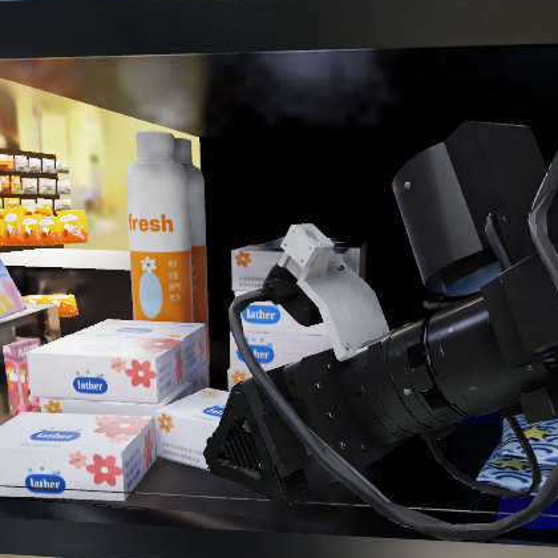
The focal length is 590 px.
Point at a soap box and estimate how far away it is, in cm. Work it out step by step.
Position in the image: (138, 363)
Endpoints: (28, 365), (185, 372)
Apparent size = sqrt((185 - 28)^2 + (372 - 365)^2) = 157 px
Real size: about 11.5 cm
Depth = focal length * real size / apparent size = 590 * 11.5 / 157 = 43.2 cm
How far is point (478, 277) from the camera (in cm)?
28.4
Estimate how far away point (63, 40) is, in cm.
28.1
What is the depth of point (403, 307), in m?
0.72
